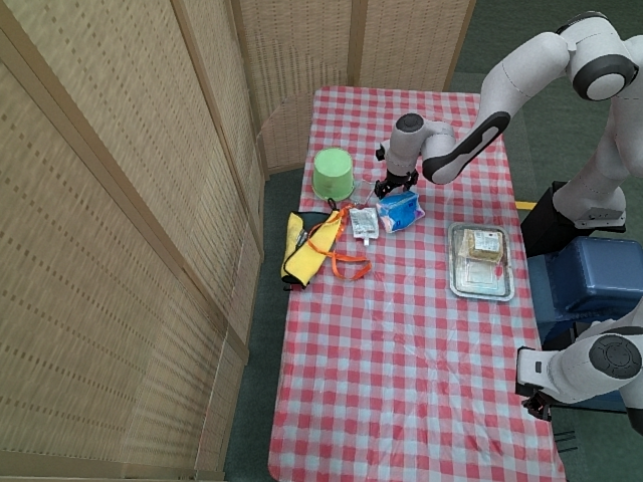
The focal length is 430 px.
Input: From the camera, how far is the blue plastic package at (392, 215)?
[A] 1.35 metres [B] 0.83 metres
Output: A
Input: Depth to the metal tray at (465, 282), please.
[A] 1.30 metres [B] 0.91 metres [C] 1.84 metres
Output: A
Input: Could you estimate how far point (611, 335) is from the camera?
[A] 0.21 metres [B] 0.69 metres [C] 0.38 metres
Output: B
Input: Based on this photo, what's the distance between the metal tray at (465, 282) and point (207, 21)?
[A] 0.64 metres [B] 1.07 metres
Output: B
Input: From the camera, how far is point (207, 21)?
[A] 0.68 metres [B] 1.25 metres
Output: B
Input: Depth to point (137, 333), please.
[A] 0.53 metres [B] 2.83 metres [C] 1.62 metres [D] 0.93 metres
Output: D
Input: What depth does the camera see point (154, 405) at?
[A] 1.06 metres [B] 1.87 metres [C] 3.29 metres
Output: A
